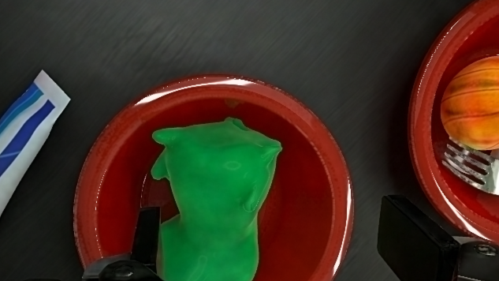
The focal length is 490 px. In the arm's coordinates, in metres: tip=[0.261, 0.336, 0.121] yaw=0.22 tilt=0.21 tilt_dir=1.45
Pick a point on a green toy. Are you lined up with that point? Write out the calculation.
Green toy: pixel (199, 260)
Where the gripper would land: (225, 176)
Offset right in the picture ≈ -0.013 m
Offset up in the picture ≈ -0.054 m
Picture right, in the arm's axes = (cos(yaw), sin(yaw)) = (cos(0.22), sin(0.22)) = (0.976, 0.218)
Picture up, in the arm's axes = (-sin(yaw), cos(yaw)) = (-0.218, 0.976)
Move = offset right × picture right + offset up × picture up = -0.013 × (0.976, 0.218) + (-0.054) × (-0.218, 0.976) = (-0.001, -0.056) m
Goal = tip + move = (0.261, 0.336) + (-0.001, -0.056) = (0.260, 0.280) m
Length of the move = √((-0.001)² + (-0.056)²) = 0.056 m
Lined up (within 0.02 m)? 0.056 ≥ 0.02, so no
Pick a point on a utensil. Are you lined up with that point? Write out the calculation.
Utensil: pixel (498, 184)
Where the gripper would land: (225, 176)
Offset right in the picture ≈ 0.200 m
Offset up in the picture ≈ -0.027 m
Picture right, in the arm's axes = (cos(yaw), sin(yaw)) = (cos(0.22), sin(0.22)) = (0.976, 0.218)
Picture up, in the arm's axes = (-sin(yaw), cos(yaw)) = (-0.218, 0.976)
Move = offset right × picture right + offset up × picture up = 0.200 × (0.976, 0.218) + (-0.027) × (-0.218, 0.976) = (0.201, 0.017) m
Goal = tip + move = (0.261, 0.336) + (0.201, 0.017) = (0.462, 0.353) m
Length of the move = √(0.201² + 0.017²) = 0.202 m
Lined up (within 0.02 m)? 0.202 ≥ 0.02, so no
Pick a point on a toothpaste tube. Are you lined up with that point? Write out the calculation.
Toothpaste tube: pixel (0, 147)
Where the gripper would land: (225, 176)
Offset right in the picture ≈ -0.129 m
Offset up in the picture ≈ 0.016 m
Picture right, in the arm's axes = (cos(yaw), sin(yaw)) = (cos(0.22), sin(0.22)) = (0.976, 0.218)
Picture up, in the arm's axes = (-sin(yaw), cos(yaw)) = (-0.218, 0.976)
Move = offset right × picture right + offset up × picture up = -0.129 × (0.976, 0.218) + 0.016 × (-0.218, 0.976) = (-0.129, -0.013) m
Goal = tip + move = (0.261, 0.336) + (-0.129, -0.013) = (0.132, 0.323) m
Length of the move = √((-0.129)² + (-0.013)²) = 0.130 m
Lined up (within 0.02 m)? 0.130 ≥ 0.02, so no
